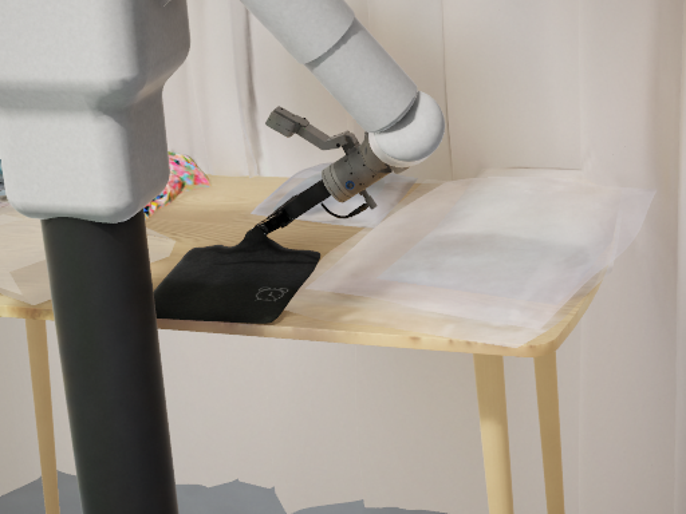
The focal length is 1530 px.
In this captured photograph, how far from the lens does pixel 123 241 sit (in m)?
1.889

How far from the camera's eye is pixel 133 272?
1.911m

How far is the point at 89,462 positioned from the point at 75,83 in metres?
0.528

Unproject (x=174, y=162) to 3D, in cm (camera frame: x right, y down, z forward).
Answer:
(-28.5, -16.0, 259.5)

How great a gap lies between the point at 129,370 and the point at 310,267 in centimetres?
38.0

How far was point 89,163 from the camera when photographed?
5.947ft

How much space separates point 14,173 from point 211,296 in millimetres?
393

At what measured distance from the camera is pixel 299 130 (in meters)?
2.208

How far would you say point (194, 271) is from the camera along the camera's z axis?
2.234 m

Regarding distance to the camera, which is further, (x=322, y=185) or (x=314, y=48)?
(x=322, y=185)

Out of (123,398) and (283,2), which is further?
(123,398)

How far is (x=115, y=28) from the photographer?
1716mm

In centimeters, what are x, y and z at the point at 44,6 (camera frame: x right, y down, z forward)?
(-33.6, -28.3, 172.4)

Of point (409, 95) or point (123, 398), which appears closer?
point (409, 95)

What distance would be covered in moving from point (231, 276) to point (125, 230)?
1.123 feet

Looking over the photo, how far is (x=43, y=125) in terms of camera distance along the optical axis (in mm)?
1811

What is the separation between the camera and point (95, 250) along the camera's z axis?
6.155 feet

